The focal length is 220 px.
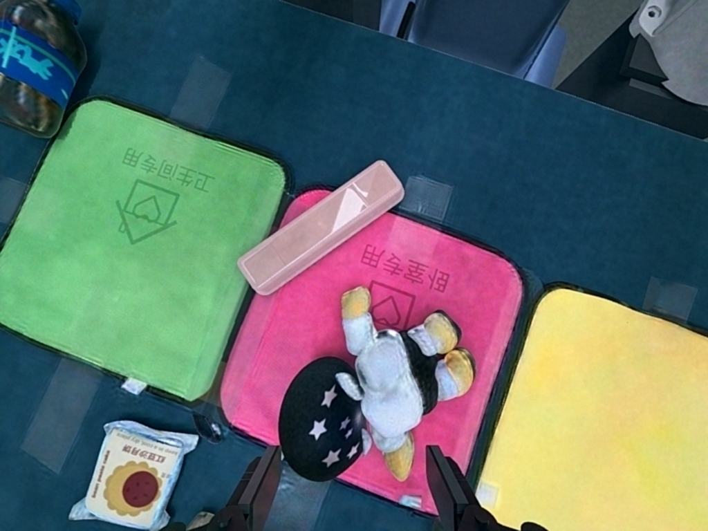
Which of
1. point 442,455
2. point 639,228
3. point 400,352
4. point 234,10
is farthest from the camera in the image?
point 234,10

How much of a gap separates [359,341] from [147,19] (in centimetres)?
47.4

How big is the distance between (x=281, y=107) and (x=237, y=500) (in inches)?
13.69

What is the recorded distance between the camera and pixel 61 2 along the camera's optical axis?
0.812 ft

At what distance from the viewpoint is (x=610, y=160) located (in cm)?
26.5

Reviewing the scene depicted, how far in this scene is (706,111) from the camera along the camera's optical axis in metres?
0.270

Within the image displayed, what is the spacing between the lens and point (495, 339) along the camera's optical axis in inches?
9.84

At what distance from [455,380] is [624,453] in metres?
0.223

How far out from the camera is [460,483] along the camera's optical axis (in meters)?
0.109

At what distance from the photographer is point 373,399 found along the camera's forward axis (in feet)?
0.634

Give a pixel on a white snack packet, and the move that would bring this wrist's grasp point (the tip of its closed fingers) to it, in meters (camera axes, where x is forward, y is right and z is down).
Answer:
(137, 474), offset (0.092, -0.221, 0.099)

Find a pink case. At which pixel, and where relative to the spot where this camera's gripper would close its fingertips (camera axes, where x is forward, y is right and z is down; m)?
(305, 242), offset (0.095, -0.050, -0.139)

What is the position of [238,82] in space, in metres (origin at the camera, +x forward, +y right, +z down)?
(0.277, -0.143, -0.226)

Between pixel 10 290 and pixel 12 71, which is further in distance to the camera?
pixel 10 290

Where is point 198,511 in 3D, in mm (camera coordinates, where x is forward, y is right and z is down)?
(245, -170, 269)

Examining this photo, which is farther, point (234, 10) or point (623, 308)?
point (234, 10)

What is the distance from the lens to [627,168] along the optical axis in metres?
0.264

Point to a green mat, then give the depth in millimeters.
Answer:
(160, 317), 256 millimeters

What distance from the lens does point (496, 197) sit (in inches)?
10.39

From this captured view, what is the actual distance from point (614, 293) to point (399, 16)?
88.4 centimetres
